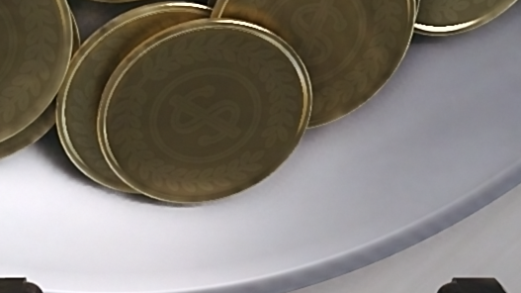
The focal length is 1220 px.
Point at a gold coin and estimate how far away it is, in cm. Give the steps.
Pixel: (216, 134)
Endpoints: (100, 145), (308, 75)
Size in pixels = √((308 − 100)² + (145 − 75)²) = 219 px
Actual size ≈ 3.4 cm
Depth = focal length × actual size ÷ size in pixels = 1220 × 3.4 ÷ 219 = 18.9 cm
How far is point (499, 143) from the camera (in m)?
0.203
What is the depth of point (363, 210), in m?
0.204
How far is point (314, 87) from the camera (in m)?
0.194
